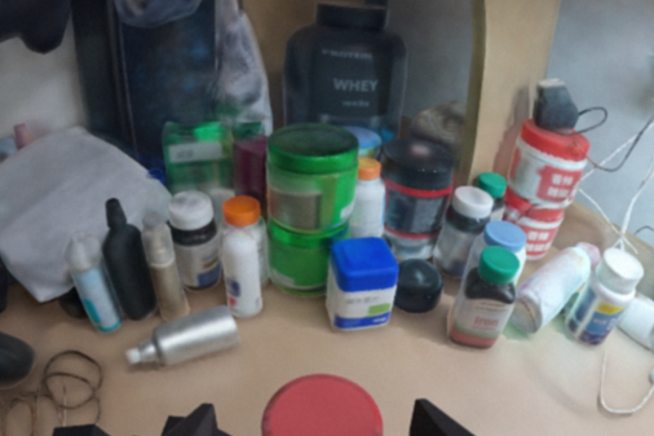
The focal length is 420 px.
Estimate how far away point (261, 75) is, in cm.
59.2
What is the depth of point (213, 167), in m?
0.532
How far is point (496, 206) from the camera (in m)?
0.526
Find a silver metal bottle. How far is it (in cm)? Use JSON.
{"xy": [193, 330], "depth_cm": 39.3}
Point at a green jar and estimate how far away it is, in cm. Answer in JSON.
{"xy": [312, 175], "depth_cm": 39.4}
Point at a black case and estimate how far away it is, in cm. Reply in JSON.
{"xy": [5, 364], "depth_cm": 30.7}
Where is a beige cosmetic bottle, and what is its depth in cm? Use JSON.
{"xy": [154, 242], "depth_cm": 37.8}
